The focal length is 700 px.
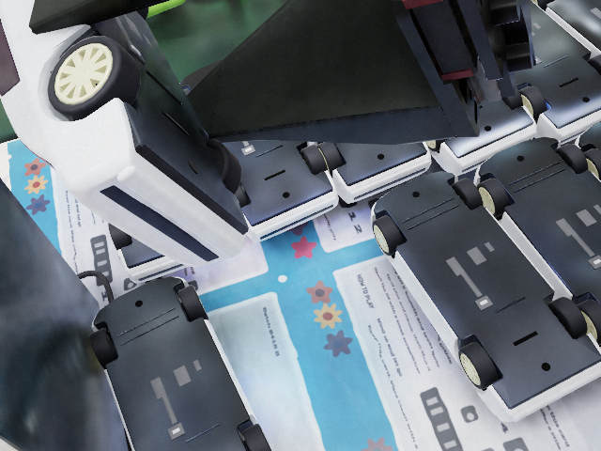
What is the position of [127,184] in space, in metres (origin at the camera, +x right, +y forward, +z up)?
(-0.034, 0.137, 0.008)

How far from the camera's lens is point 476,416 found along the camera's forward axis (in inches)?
12.56

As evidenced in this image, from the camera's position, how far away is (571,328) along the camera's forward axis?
299mm

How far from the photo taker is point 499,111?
371 millimetres

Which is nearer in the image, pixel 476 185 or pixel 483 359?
pixel 483 359

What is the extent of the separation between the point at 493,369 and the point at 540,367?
0.020 meters

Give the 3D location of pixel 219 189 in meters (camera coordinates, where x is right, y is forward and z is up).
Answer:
(-0.020, 0.170, 0.009)

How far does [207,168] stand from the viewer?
17.0cm

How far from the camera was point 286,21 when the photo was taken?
20.3 cm

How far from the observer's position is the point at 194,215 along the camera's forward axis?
15.4 cm

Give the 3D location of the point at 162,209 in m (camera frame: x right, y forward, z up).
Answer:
(-0.029, 0.148, 0.003)

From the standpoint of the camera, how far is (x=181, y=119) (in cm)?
17.5

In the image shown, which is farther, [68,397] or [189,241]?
[68,397]

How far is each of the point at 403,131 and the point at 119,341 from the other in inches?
7.70

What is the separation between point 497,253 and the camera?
32.6 centimetres

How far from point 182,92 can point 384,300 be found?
190 millimetres

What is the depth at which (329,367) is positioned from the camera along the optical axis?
340 millimetres

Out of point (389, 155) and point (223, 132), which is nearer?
point (223, 132)

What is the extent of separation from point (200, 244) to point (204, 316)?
173 mm

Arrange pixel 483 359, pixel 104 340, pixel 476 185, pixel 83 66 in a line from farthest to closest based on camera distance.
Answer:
pixel 476 185, pixel 104 340, pixel 483 359, pixel 83 66

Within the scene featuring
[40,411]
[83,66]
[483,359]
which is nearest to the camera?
[83,66]

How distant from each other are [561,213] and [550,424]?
0.098 meters

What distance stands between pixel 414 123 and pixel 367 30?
30 mm
